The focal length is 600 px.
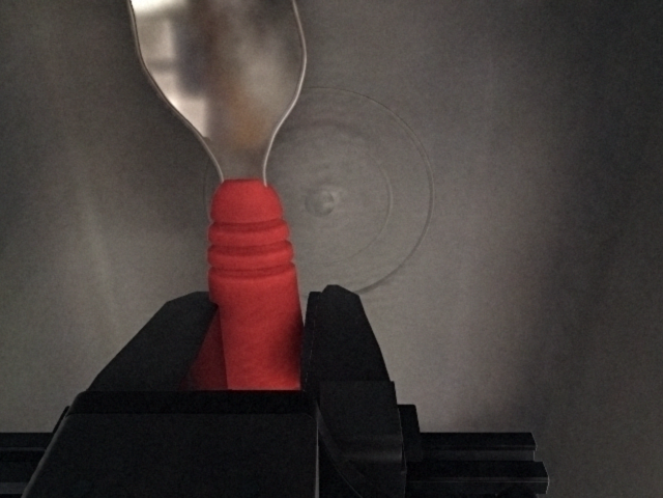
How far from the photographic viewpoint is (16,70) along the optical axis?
0.452 ft

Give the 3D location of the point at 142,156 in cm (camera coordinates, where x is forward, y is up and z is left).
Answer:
(15.7, 2.4, 4.9)

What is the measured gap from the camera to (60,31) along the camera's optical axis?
0.142m

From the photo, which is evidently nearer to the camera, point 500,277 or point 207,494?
point 207,494

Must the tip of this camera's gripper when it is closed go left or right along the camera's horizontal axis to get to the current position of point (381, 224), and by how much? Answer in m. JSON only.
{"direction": "right", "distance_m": 0.029}

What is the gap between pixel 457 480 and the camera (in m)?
0.095

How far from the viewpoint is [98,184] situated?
0.528 feet

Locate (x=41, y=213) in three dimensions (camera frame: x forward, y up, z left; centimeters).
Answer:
(15.3, 0.9, 7.3)

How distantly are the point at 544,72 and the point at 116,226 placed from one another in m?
0.120

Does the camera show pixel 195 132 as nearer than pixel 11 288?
Yes

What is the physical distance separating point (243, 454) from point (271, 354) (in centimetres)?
7.0

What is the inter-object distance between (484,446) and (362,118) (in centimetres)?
8.6

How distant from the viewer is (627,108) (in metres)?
0.148

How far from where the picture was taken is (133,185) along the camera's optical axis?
0.529 ft

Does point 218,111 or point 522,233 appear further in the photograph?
point 522,233

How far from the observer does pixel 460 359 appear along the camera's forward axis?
0.623ft

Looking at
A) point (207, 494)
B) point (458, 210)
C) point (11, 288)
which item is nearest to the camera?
point (207, 494)

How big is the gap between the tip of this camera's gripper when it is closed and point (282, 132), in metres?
0.050

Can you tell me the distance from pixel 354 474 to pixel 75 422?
0.032 meters

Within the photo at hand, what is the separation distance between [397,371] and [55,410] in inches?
3.94

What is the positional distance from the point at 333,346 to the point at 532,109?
0.277ft

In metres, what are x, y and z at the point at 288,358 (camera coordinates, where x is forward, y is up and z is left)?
(0.132, -0.024, 0.009)

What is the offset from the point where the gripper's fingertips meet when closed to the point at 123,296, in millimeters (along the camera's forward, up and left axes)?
(39, 3, 46)

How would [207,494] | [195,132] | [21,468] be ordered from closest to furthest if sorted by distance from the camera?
[207,494] → [21,468] → [195,132]

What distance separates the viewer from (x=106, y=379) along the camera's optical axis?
0.102 meters

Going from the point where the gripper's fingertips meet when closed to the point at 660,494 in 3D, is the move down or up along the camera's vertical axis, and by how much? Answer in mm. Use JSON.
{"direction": "down", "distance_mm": 41}

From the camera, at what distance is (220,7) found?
0.372 ft
